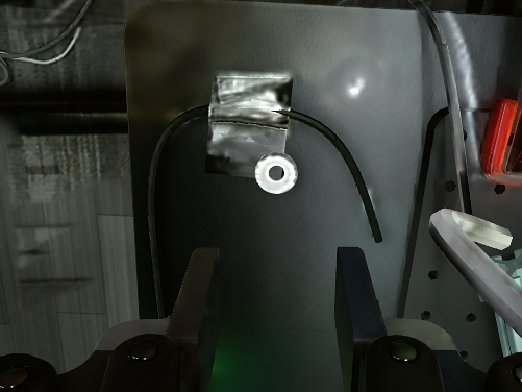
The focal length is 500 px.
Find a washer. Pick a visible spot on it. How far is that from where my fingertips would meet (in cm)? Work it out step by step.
Where the fingertips would meet: at (277, 281), depth ≈ 12.8 cm
Washer: at (283, 182), depth ≈ 26.2 cm
Forward = object depth - fingertip depth = 26.2 - 12.8 = 13.4 cm
Right of the fingertips ≈ 0.2 cm
Down from the fingertips ≈ -3.2 cm
Distance = sqrt(forward^2 + right^2 + down^2) = sqrt(13.4^2 + 0.2^2 + (-3.2)^2) = 13.8 cm
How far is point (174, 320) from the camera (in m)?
0.094
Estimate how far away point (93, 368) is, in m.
0.085
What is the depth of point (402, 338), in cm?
8.4
